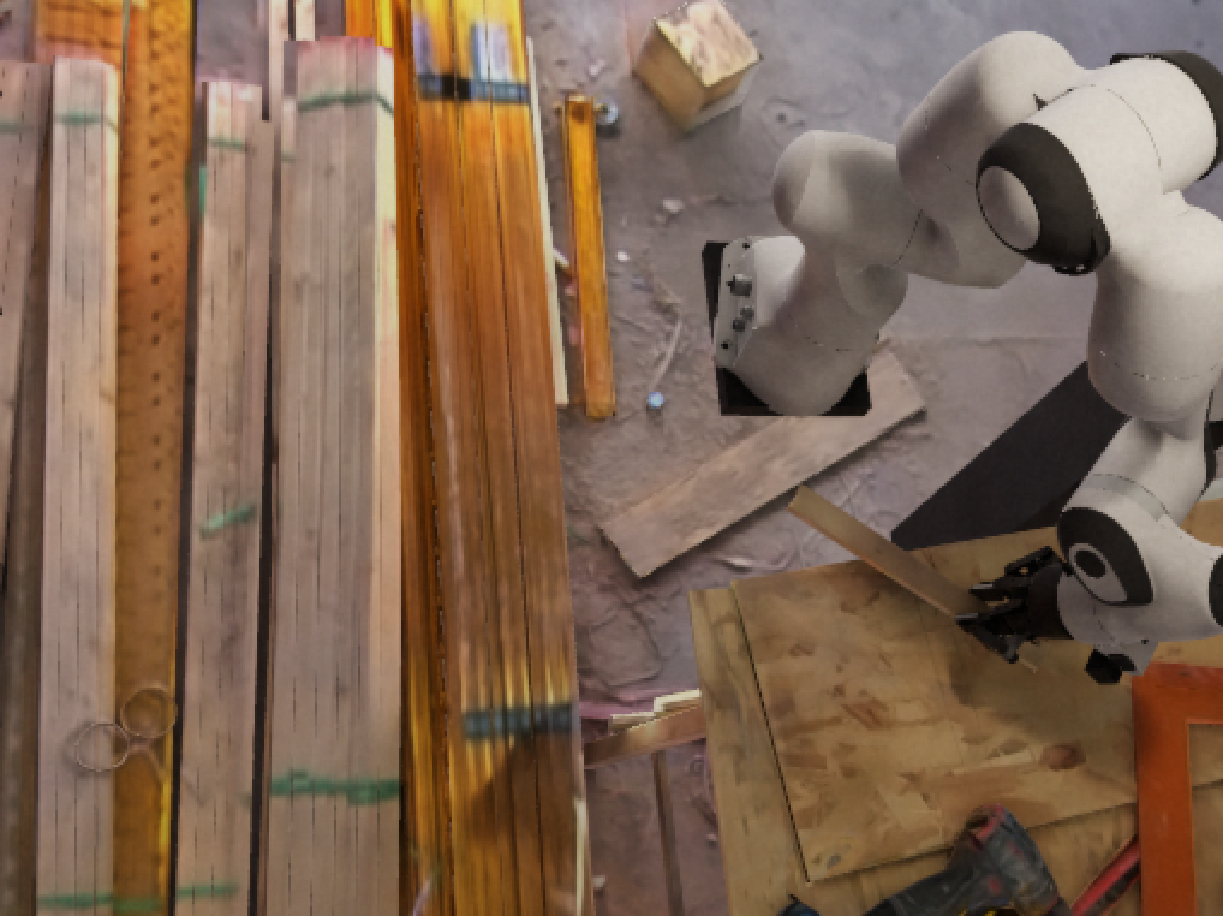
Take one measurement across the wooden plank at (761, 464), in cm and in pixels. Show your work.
Actual size ≈ 10.6 cm
Endpoints: (746, 440), (779, 494)
Size in the image = √((779 − 746)² + (494 − 440)²) = 63 px
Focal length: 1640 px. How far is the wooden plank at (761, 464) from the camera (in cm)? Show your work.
Depth = focal length × actual size ÷ size in the image = 1640 × 10.6 ÷ 63 = 275.9 cm
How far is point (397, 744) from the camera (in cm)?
224.7
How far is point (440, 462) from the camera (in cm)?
245.3
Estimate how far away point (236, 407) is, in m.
2.431
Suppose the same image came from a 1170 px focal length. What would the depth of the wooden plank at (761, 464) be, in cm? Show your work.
Depth = focal length × actual size ÷ size in the image = 1170 × 10.6 ÷ 63 = 196.9 cm
